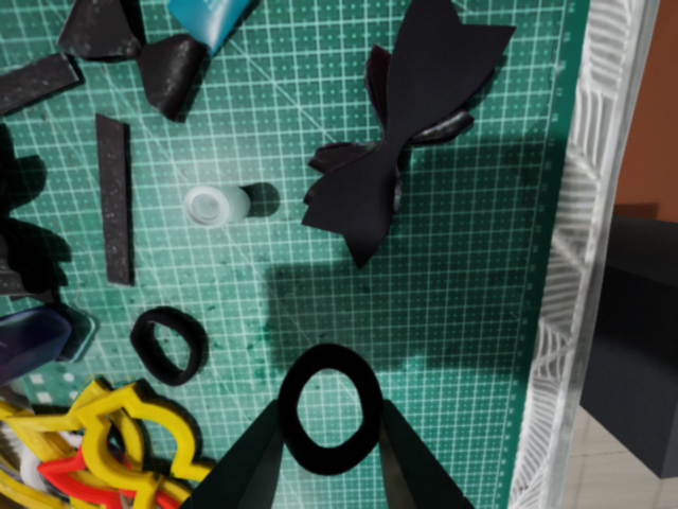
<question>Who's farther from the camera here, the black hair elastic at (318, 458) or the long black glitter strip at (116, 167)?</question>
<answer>long black glitter strip</answer>
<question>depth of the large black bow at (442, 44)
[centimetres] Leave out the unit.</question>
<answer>9.2</answer>
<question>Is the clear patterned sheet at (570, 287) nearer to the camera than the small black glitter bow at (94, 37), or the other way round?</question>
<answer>small black glitter bow</answer>
